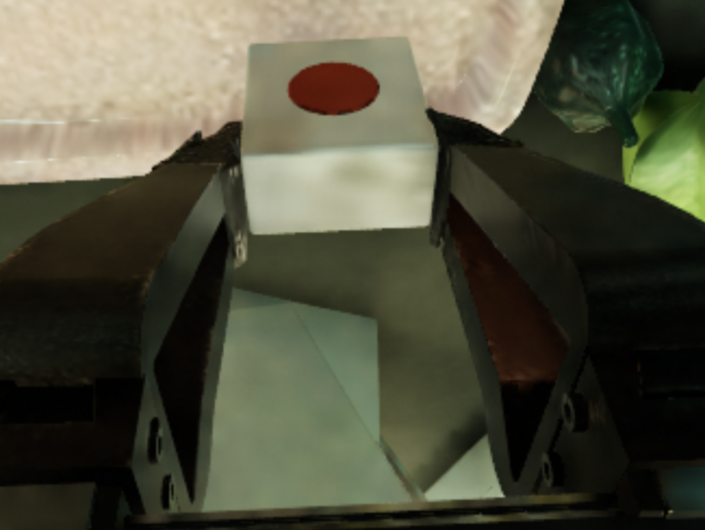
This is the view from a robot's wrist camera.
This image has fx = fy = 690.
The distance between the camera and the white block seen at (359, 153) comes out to 121 mm.
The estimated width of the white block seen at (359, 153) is 34 mm.
